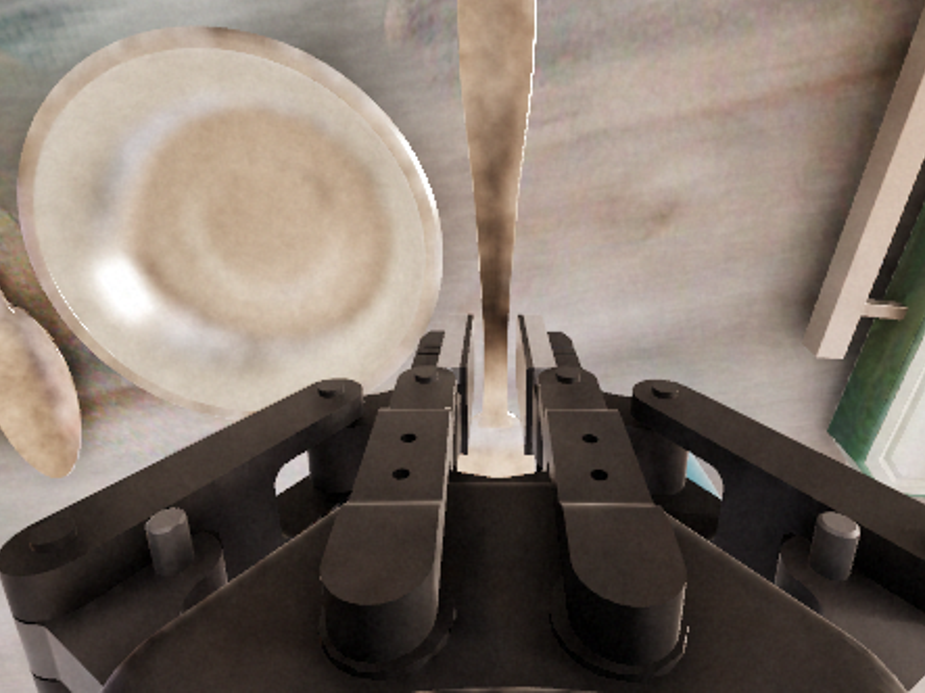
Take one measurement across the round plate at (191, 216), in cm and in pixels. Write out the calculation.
True size: about 14.3 cm
Edge pixels: (29, 257), (425, 178)
Size in pixels = sqrt((425 - 29)^2 + (257 - 178)^2) = 404 px
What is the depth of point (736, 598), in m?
0.067
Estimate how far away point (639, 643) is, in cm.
5.7
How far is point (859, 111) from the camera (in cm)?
22.2
